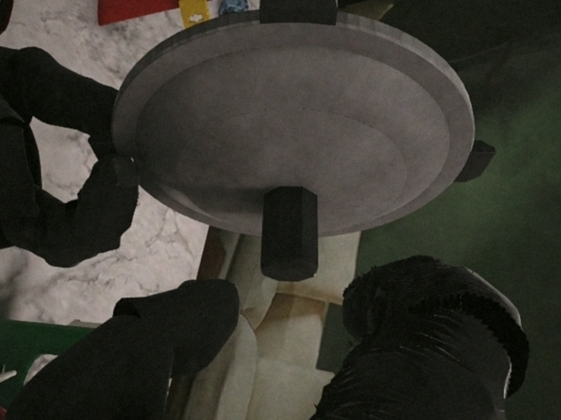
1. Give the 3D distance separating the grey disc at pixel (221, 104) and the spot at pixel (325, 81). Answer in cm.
About 3.2 centimeters, straight-line.
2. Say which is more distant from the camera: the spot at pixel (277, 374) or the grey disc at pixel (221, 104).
The spot at pixel (277, 374), it's more distant.
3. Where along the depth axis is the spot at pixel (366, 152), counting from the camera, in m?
About 0.159 meters from the camera.
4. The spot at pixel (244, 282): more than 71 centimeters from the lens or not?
Yes.
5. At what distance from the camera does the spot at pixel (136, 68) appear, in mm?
Looks like 147 millimeters.
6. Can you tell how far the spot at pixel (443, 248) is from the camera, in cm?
87.2 centimeters or so.
